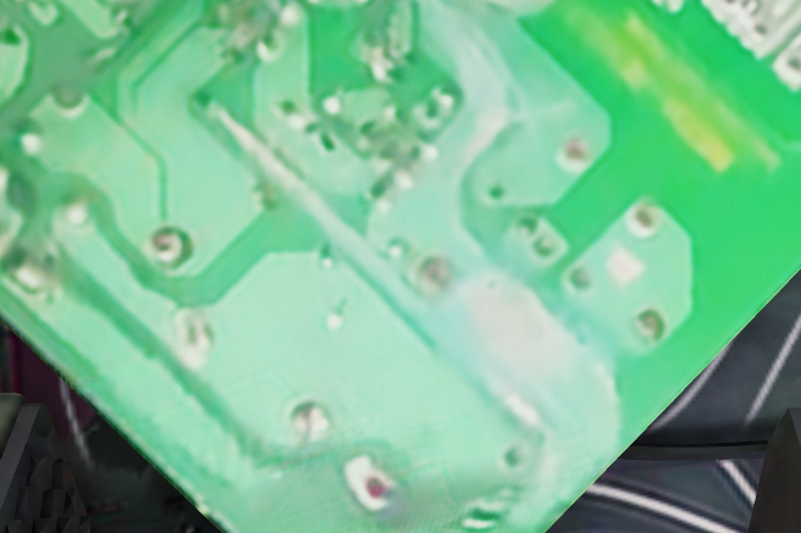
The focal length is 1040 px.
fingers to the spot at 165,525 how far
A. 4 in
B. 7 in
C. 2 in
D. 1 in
C
